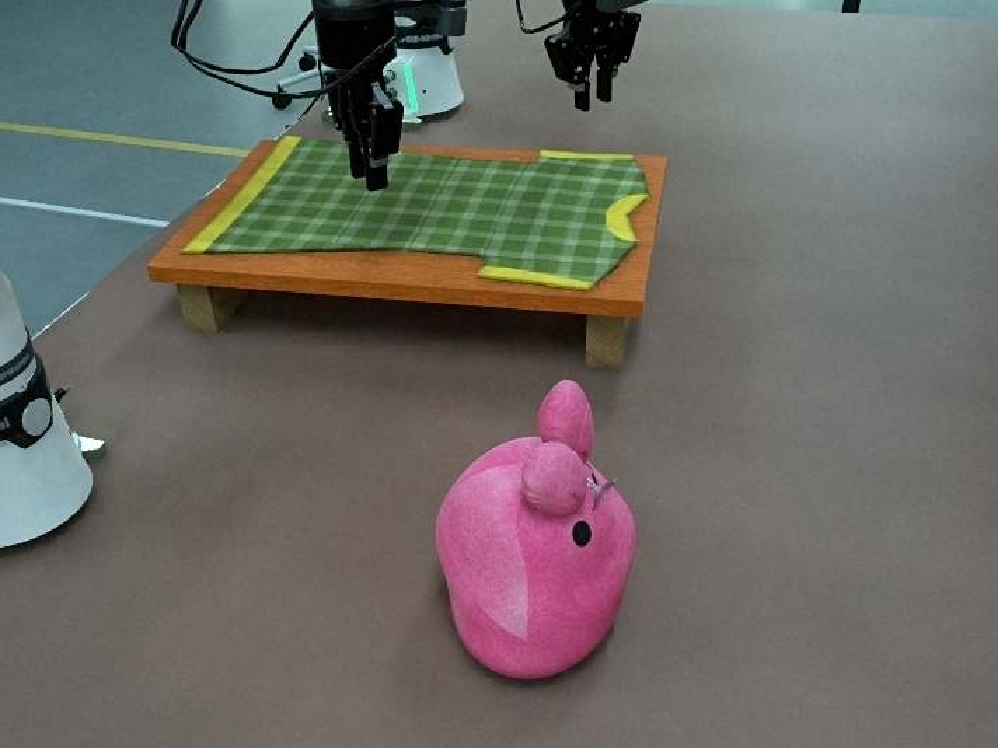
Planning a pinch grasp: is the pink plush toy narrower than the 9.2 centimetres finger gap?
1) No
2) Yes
1) No
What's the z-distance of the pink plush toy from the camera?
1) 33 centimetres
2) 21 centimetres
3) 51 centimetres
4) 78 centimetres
4) 78 centimetres
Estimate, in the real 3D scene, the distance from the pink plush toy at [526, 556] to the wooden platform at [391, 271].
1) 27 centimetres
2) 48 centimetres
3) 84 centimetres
2) 48 centimetres
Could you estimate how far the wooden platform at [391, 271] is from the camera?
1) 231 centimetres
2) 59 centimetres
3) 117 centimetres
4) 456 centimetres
3) 117 centimetres
